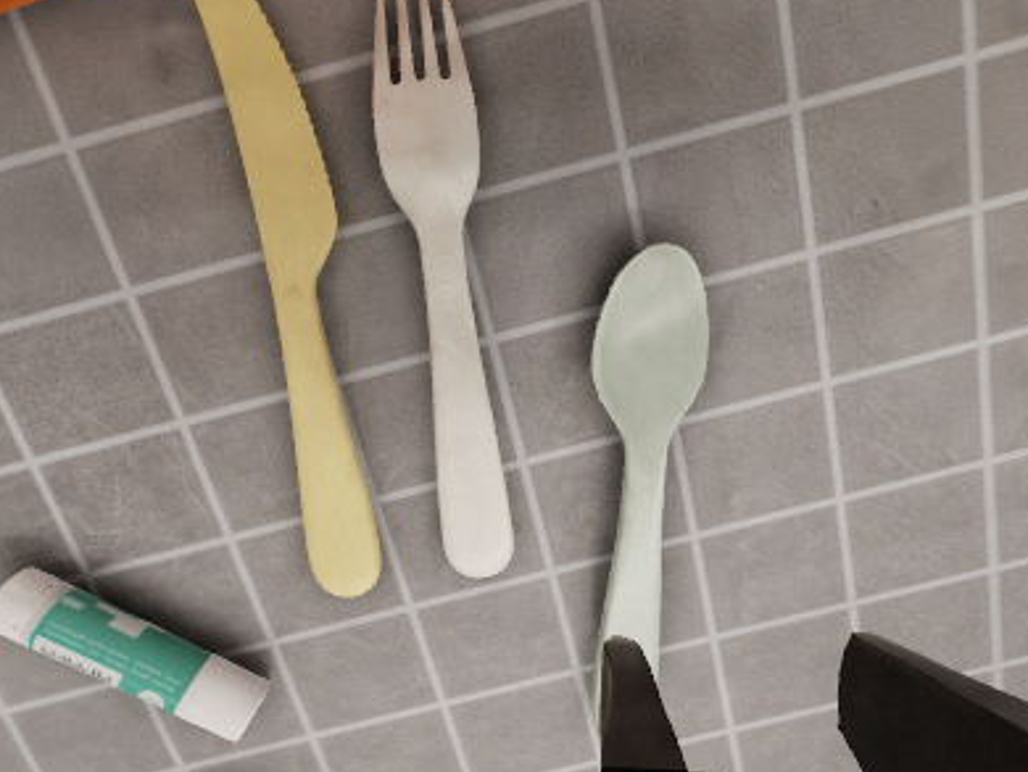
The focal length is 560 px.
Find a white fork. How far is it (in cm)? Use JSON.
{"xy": [446, 140], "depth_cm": 13.8}
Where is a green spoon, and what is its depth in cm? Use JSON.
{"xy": [636, 370], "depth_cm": 16.3}
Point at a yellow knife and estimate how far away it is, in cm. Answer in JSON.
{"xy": [291, 209], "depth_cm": 15.0}
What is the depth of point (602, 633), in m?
0.180
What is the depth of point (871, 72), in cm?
15.0
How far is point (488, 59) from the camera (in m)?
0.147
